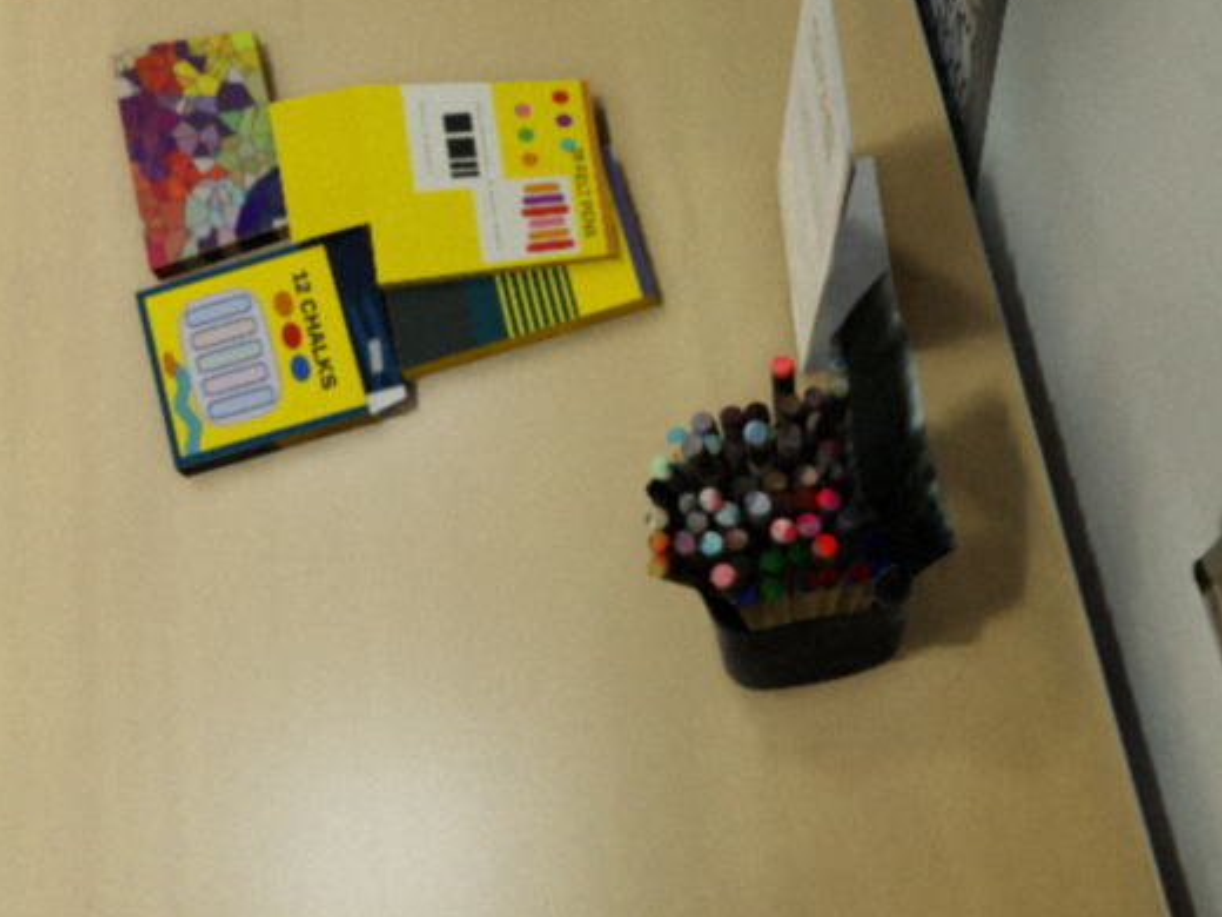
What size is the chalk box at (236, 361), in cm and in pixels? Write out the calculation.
Real size ≈ 16.7 cm
Opposite edges: (155, 385), (384, 318)
Apparent size = √((384 - 155)² + (385 - 318)²) = 239 px
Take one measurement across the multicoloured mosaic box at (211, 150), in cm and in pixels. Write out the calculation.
Real size ≈ 10.9 cm
Opposite edges: (130, 166), (274, 139)
Apparent size = √((274 - 130)² + (166 - 139)²) = 147 px
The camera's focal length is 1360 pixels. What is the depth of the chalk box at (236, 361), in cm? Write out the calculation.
Distance = focal length × real size / apparent size = 1360 × 16.7 / 239 = 95.0 cm
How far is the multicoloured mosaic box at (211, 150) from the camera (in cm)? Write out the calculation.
Distance = focal length × real size / apparent size = 1360 × 10.9 / 147 = 100.8 cm
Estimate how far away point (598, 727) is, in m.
0.909
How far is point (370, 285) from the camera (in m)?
1.007
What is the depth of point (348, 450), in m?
0.979
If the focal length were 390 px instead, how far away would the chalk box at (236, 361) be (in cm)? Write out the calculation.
Distance = focal length × real size / apparent size = 390 × 16.7 / 239 = 27.3 cm
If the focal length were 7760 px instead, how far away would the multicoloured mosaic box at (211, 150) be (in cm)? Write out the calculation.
Distance = focal length × real size / apparent size = 7760 × 10.9 / 147 = 575.4 cm
